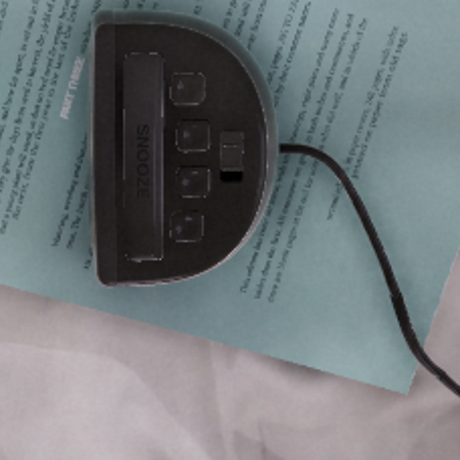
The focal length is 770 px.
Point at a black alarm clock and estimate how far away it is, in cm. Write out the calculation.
Pixel: (168, 216)
Edges: (182, 12), (182, 280)
Apparent size = 280 - 12 = 268 px
Physical size: about 9.2 cm
Distance = focal length * physical size / apparent size = 770 * 9.2 / 268 = 26.4 cm
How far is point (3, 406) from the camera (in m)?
0.336
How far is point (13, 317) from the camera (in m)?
0.330
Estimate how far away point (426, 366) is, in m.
0.283
